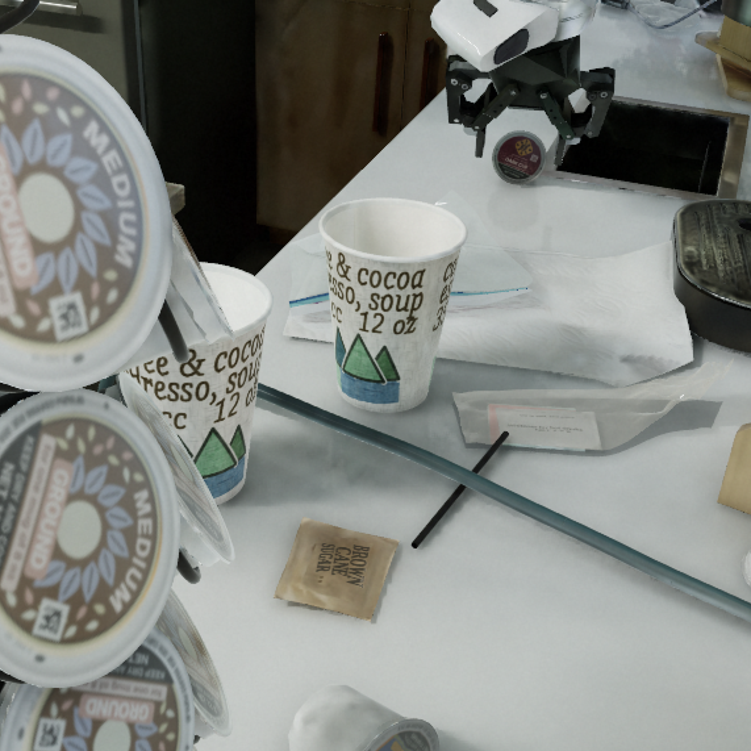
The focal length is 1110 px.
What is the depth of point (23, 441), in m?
0.18
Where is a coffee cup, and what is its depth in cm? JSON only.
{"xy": [389, 353], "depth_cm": 66.6}
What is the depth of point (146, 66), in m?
2.20
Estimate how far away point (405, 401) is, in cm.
69.3
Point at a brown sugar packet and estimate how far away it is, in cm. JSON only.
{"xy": [341, 578], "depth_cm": 55.4}
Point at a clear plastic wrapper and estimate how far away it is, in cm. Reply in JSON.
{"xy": [570, 428], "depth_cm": 67.9}
